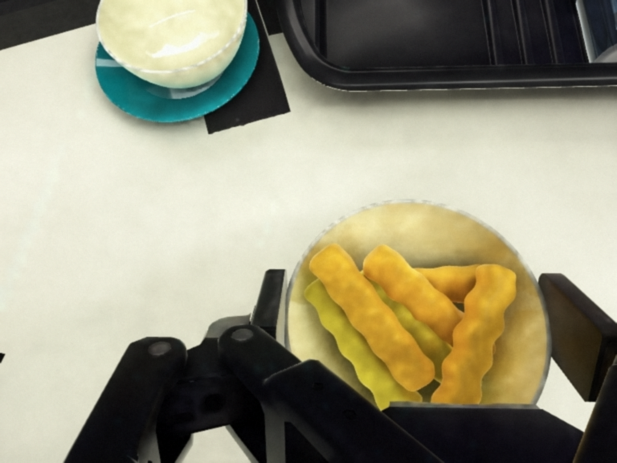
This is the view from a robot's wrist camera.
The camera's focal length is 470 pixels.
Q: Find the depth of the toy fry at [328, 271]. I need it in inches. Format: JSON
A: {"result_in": 5.9}
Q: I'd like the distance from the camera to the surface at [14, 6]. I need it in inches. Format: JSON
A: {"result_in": 53.6}
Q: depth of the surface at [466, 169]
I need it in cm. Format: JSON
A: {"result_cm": 25.9}
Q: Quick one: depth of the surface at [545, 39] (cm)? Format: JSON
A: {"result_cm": 28.2}
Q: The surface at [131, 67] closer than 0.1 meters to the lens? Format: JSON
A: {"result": false}
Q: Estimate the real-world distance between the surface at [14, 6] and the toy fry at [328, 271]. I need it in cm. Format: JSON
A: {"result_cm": 162.1}
